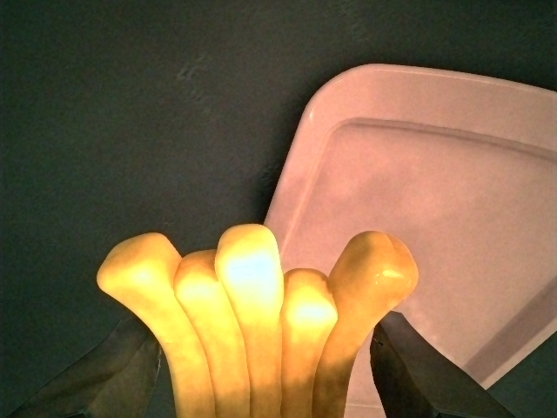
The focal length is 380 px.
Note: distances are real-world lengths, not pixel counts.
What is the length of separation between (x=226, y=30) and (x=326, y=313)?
84mm

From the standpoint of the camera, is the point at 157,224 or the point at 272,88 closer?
the point at 272,88

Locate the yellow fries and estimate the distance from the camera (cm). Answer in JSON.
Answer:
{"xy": [217, 363], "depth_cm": 8.1}

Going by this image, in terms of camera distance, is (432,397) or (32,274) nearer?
(432,397)

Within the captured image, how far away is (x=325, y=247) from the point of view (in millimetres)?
160

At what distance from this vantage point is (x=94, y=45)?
112 millimetres

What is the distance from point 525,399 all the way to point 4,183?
311 mm

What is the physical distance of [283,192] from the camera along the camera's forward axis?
130mm

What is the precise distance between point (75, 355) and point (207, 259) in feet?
0.605

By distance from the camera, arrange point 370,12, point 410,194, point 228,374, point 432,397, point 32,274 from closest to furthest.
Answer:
point 432,397, point 228,374, point 370,12, point 410,194, point 32,274

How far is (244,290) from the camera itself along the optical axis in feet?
0.210

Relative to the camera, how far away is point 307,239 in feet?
0.514

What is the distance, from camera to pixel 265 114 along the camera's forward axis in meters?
0.126

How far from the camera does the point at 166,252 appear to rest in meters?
0.068

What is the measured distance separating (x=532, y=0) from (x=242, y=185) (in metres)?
0.104

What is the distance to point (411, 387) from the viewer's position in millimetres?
67

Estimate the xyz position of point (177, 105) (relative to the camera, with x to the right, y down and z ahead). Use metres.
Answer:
(-0.032, -0.033, 0.123)

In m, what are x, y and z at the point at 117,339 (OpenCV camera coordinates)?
(-0.033, 0.027, 0.079)
